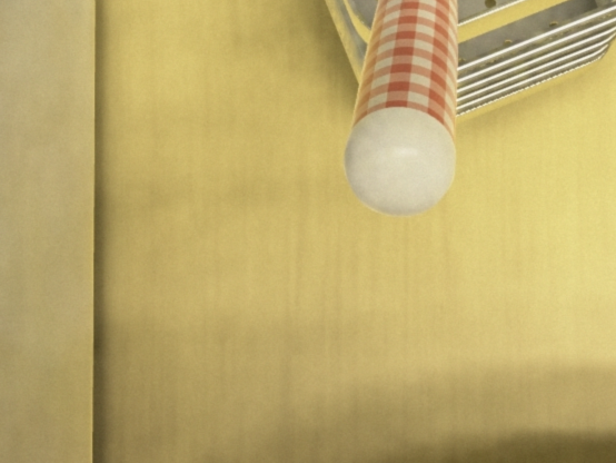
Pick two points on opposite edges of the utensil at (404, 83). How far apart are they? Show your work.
Physical size ≈ 1.4 cm
Edges: (359, 83), (456, 85)
Size in pixels = sqrt((456 - 359)^2 + (85 - 83)^2) = 97 px
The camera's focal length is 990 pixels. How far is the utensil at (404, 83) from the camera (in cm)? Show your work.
Depth = focal length * physical size / size in pixels = 990 * 1.4 / 97 = 14.3 cm
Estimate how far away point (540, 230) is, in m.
0.284
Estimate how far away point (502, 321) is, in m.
0.282
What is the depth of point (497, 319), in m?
0.282
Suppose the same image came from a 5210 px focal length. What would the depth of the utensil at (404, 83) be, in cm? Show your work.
Depth = focal length * physical size / size in pixels = 5210 * 1.4 / 97 = 75.2 cm
